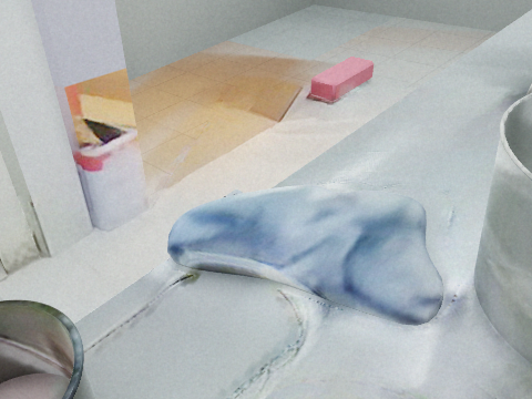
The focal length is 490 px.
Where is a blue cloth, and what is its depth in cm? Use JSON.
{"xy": [388, 268], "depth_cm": 39.6}
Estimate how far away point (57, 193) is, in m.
1.708
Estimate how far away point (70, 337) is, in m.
0.277
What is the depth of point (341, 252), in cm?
41.1
